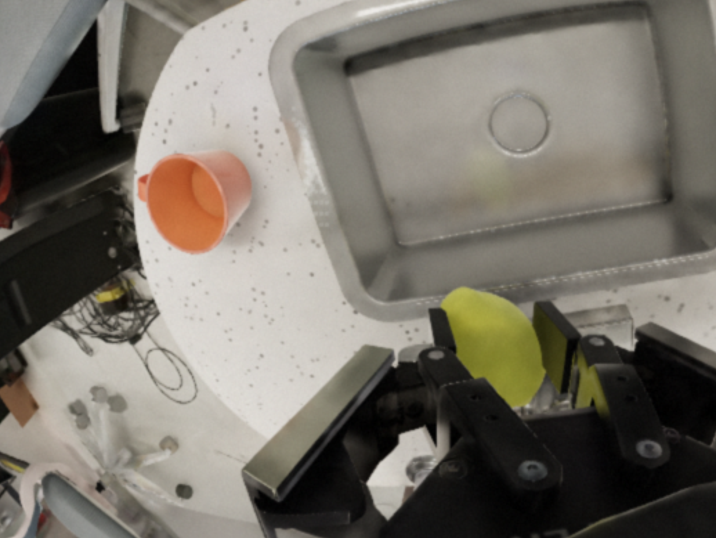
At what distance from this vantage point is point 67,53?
0.392 m

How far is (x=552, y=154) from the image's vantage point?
0.263m

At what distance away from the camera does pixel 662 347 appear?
104 mm

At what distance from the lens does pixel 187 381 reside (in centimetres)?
125.7

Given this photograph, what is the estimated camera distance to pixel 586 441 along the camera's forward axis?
0.080 meters

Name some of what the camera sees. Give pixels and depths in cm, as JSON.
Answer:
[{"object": "sink", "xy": [506, 107], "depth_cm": 26.0}, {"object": "orange mug", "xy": [187, 190], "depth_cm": 25.9}, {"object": "chair", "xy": [97, 534], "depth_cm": 115.0}]

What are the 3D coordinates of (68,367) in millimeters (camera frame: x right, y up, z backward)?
(-1191, -383, -1478)

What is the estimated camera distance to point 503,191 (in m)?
0.284

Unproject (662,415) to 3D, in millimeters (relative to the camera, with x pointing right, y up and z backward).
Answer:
(91, -44, -103)

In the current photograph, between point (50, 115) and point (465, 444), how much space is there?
37.03 inches

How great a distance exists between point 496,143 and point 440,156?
0.131 feet

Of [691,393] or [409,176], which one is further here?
[409,176]

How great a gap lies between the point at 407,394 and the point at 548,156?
21.4 cm

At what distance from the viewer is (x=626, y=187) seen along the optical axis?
0.256 metres

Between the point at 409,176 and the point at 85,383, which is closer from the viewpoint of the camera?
the point at 409,176

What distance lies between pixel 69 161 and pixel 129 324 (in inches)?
25.02

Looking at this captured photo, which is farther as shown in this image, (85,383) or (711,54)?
(85,383)

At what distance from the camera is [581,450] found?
0.078m
